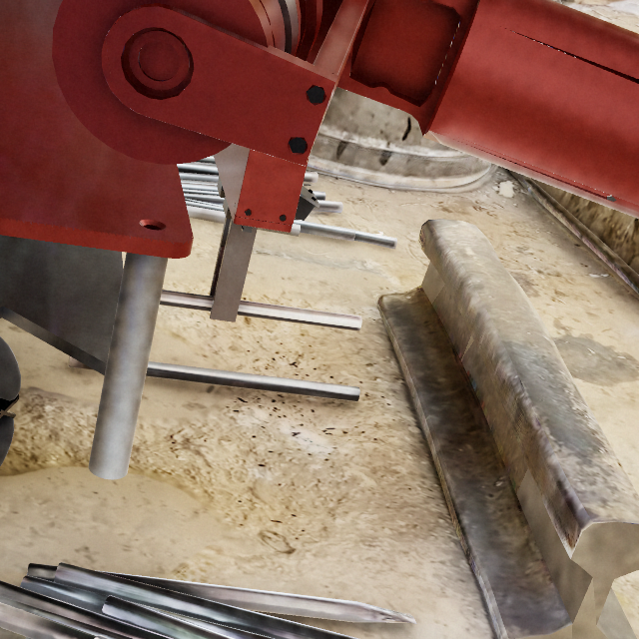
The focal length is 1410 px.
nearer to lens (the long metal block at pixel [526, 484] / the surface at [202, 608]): surface at [202, 608]
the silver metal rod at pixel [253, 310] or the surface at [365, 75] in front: surface at [365, 75]
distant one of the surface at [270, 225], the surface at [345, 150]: surface at [345, 150]
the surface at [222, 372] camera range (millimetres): 1106
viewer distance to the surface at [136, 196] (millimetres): 692
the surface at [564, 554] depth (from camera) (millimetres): 895
